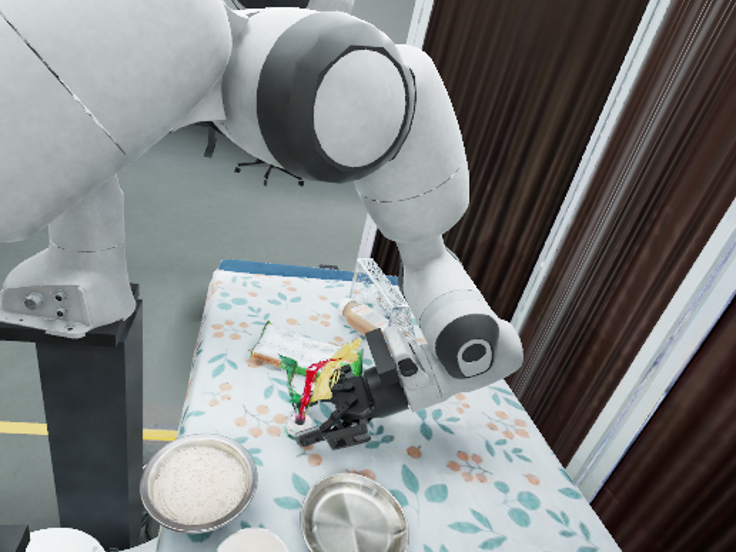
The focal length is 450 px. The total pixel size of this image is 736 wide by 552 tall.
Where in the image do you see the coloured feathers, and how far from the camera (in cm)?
[300, 418], 66.5 cm

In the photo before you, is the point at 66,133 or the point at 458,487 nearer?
the point at 66,133

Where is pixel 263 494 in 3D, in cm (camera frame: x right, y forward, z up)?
(-13.6, 57.6, -28.1)

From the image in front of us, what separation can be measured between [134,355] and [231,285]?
24.4cm

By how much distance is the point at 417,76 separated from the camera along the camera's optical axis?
1.169 ft

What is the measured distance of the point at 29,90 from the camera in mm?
209

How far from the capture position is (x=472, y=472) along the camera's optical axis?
2.279 feet

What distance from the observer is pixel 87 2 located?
8.45 inches

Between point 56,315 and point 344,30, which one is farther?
point 56,315

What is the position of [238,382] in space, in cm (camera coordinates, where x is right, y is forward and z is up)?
(-21.5, 73.6, -17.7)

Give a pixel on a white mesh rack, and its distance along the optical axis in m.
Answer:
(391, 321), 0.849 m

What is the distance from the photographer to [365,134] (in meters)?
0.27

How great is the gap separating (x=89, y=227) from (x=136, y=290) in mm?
214

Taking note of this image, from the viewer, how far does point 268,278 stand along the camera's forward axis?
41.64 inches

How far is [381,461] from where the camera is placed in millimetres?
670

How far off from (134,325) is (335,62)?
2.463 feet

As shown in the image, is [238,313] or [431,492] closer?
[431,492]

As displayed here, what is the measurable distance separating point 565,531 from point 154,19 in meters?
0.74

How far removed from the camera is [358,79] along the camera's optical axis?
253 mm
